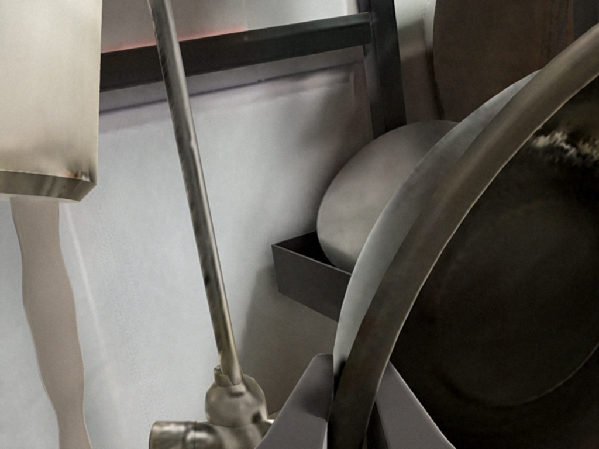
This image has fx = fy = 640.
[request] How far to the side of the end effector does the black dish rack at (371, 32) lie?
[reply] Just about 2.1 cm right.
[request] Approach-axis distance from fingertips to the black dish rack at (371, 32), please.
[reply] Around 35.0 cm forward.
